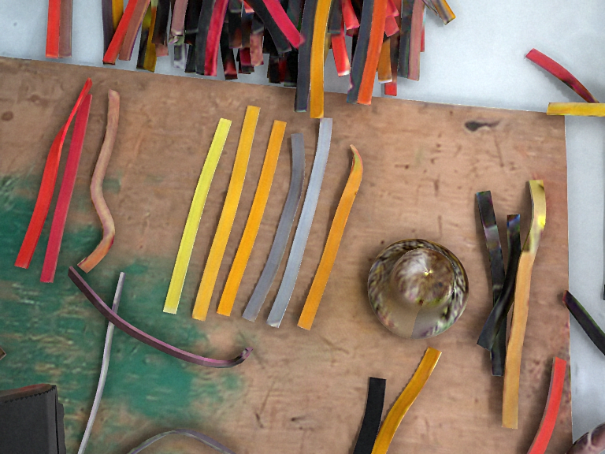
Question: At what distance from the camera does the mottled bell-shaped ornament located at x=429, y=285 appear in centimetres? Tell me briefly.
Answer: Depth: 30.8 cm.

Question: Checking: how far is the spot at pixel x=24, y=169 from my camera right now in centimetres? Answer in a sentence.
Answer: I'd say 38.1 cm.

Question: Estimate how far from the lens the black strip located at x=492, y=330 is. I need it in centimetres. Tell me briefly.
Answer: Looks like 33.4 cm.

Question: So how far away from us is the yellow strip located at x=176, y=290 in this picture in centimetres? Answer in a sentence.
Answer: It's 35.3 cm away.

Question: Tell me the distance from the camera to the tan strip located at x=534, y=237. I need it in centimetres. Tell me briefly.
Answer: Approximately 34.6 cm.

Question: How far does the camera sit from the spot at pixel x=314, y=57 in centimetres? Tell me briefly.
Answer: Estimated at 36.8 cm.

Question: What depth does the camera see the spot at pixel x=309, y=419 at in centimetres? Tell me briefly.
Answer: About 33.2 cm from the camera.

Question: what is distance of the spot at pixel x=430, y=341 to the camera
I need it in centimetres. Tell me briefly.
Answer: Roughly 34.3 cm.

